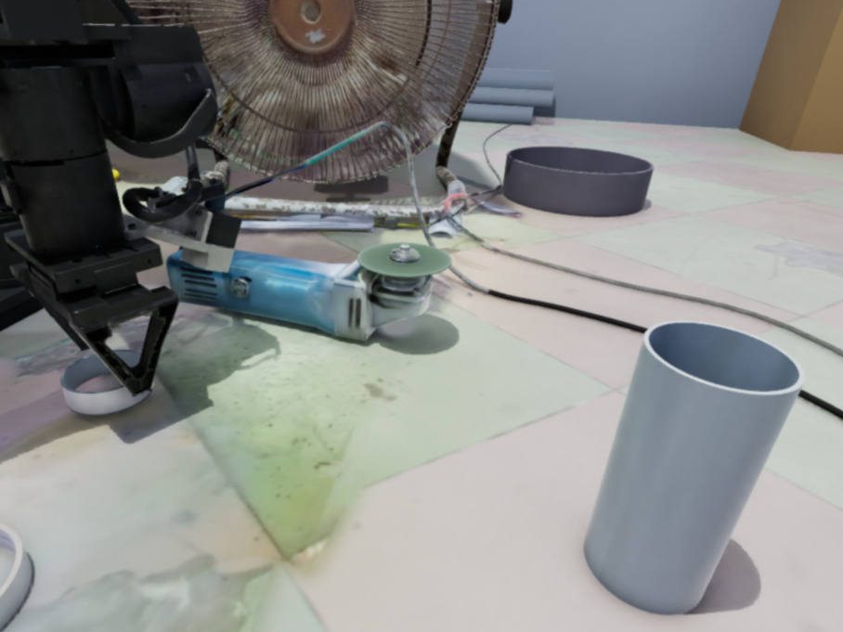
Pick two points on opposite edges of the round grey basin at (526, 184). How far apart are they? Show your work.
True span ~ 23.8 cm
Opposite edges: (504, 173), (647, 189)
Apparent span = sqrt((647 - 504)**2 + (189 - 173)**2) = 144 px
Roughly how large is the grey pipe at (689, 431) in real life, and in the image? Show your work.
True span ~ 14.3 cm
Opposite edges: (612, 593), (738, 329)
Apparent span = sqrt((738 - 612)**2 + (593 - 329)**2) = 293 px
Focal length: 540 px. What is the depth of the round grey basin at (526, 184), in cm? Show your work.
Depth = focal length * true span / apparent span = 540 * 23.8 / 144 = 89.2 cm
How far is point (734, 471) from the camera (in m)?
0.219
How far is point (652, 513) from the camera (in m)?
0.241
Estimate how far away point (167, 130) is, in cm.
35.0
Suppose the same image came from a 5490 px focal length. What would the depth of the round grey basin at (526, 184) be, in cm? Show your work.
Depth = focal length * true span / apparent span = 5490 * 23.8 / 144 = 907.4 cm
